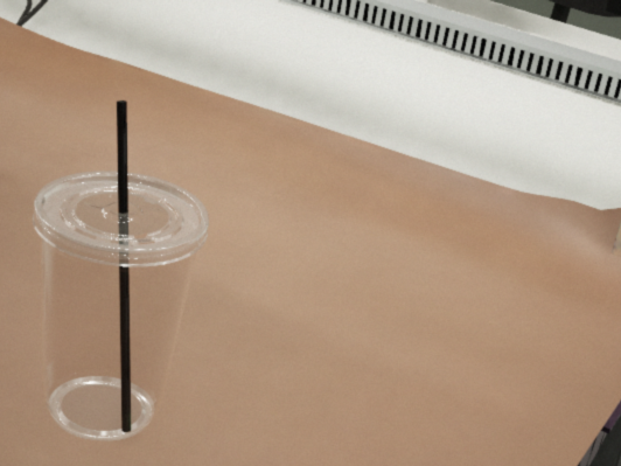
the spot at (551, 95) minus the clear lid at (110, 238) depth (cm)	82
the spot at (414, 345) minus the clear cup at (109, 341) depth (cm)	21
the spot at (314, 207) minus the black straw at (123, 122) depth (cm)	39
the spot at (494, 8) minus the spot at (330, 284) depth (cm)	83
measured depth of the spot at (216, 134) (cm)	121
depth reading for the spot at (461, 272) (cm)	105
